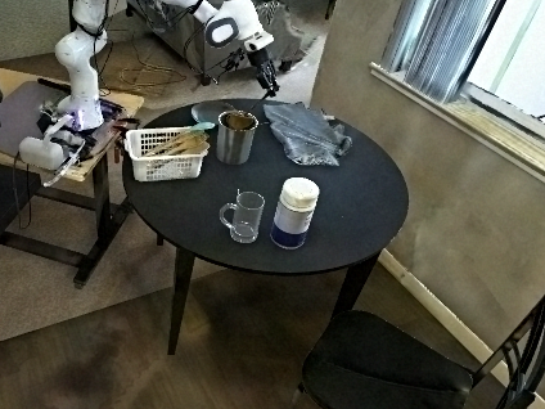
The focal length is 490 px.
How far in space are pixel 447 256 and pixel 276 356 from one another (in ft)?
2.89

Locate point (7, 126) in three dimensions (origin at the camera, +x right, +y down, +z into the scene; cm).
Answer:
(-114.3, -34.5, 189.4)

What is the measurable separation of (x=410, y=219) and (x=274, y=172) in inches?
35.25

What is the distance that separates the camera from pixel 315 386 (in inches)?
65.70

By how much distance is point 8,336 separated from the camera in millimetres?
1944

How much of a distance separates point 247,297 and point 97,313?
73.7cm

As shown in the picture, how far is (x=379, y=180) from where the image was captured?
79.52 inches

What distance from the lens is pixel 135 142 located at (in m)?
1.83

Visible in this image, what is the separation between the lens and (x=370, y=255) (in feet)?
5.59

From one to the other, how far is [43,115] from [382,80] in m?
1.56

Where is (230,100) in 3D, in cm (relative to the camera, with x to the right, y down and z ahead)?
(-22.0, -48.0, 230.9)

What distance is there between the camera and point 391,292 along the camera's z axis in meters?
2.64

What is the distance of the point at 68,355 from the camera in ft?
6.41

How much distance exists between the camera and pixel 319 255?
1.65 m

